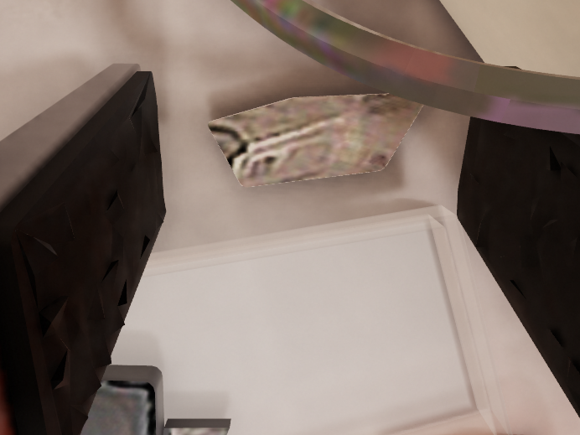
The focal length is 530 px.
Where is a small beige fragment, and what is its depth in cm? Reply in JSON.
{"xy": [286, 130], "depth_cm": 9.4}
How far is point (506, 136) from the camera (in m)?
0.066
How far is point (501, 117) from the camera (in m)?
0.045
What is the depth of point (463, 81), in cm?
4.4
